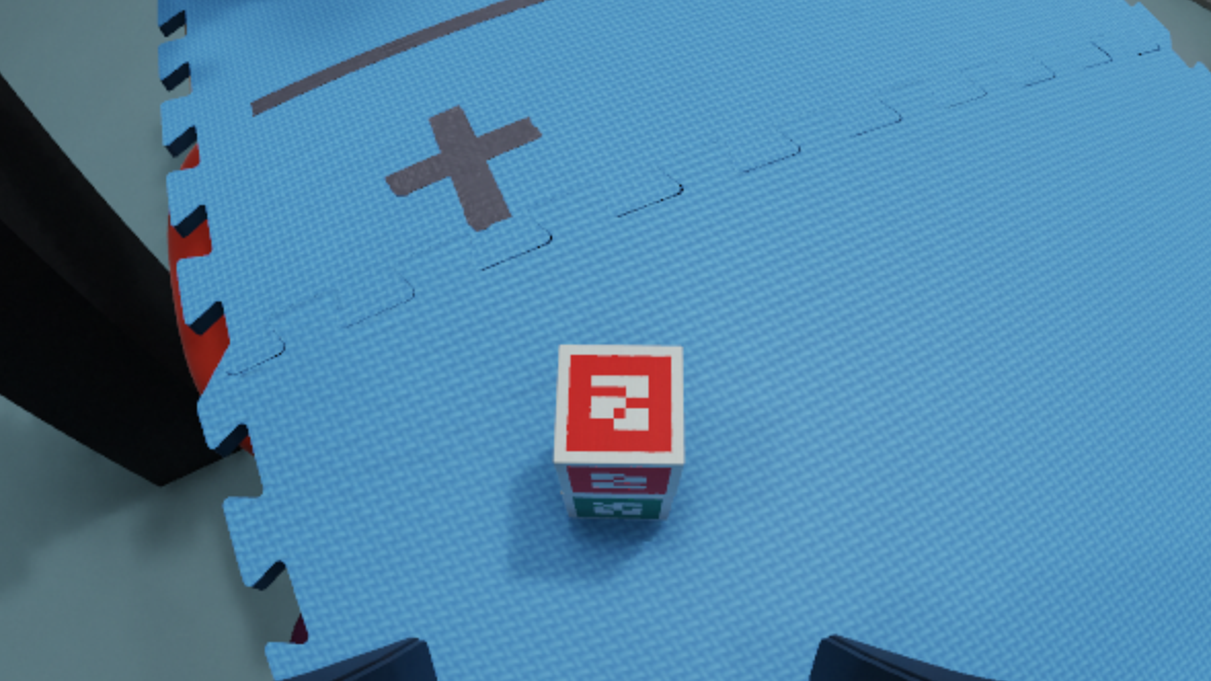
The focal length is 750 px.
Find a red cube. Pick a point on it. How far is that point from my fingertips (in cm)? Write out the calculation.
Where the fingertips would meet: pixel (624, 663), depth ≈ 11.0 cm
Red cube: pixel (631, 450), depth ≈ 18.7 cm
Ahead = object depth - fingertip depth = 18.7 - 11.0 = 7.7 cm
Right of the fingertips ≈ 0.3 cm
Down from the fingertips ≈ -2.6 cm
Straight-line distance = √(ahead² + right² + down²) = √(7.7² + 0.3² + (-2.6)²) = 8.1 cm
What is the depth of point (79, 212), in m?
0.50
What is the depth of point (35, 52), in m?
1.09
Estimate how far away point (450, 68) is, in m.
0.33
